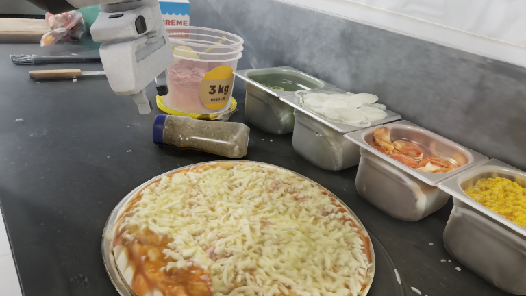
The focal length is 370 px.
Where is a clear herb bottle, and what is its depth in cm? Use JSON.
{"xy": [203, 138], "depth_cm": 64.7}
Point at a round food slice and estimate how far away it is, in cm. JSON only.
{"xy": [410, 146], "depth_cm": 65.0}
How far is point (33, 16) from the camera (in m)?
1.547
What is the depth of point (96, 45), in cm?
123.8
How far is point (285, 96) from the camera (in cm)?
71.1
